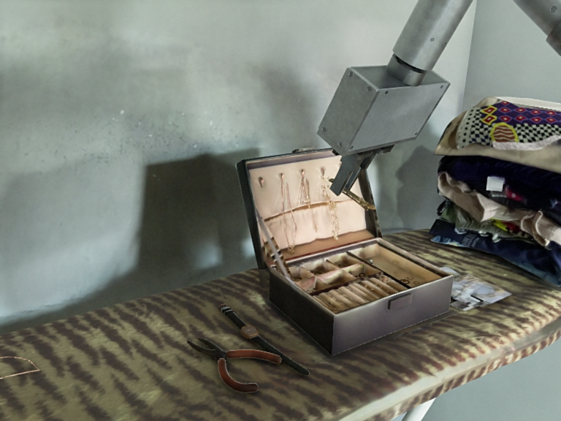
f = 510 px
From the lens, the beige cloth at (534, 133) is about 76 centimeters away.
The jewellery box at (294, 205) is at a depth of 74 centimeters.
The distance between the lens and pixel (467, 419) is 144 centimeters.
In camera coordinates, pixel (138, 36) has a depth of 71 centimeters.
The actual distance between the beige cloth at (534, 133) and the folded beige blouse at (471, 205) is close to 16 centimeters.
From where the picture was taken, the folded beige blouse at (471, 205) is about 86 centimeters away.
Along the camera's viewing axis, pixel (541, 242) is 75 centimeters out.
In camera coordinates, pixel (395, 206) has a depth of 120 centimeters.
